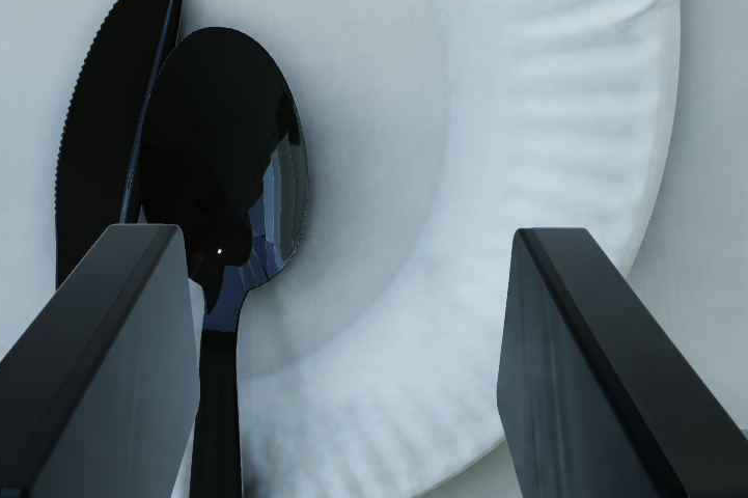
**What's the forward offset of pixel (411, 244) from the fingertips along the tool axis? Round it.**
9 centimetres

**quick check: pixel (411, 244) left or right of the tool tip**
right

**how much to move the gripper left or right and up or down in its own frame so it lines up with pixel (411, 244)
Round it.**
1 centimetre right; 3 centimetres down

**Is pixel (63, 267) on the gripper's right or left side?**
left

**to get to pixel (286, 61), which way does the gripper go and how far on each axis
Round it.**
1 centimetre left, 1 centimetre up and 9 centimetres forward

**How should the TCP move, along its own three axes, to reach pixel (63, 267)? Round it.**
6 centimetres left, 3 centimetres down and 8 centimetres forward

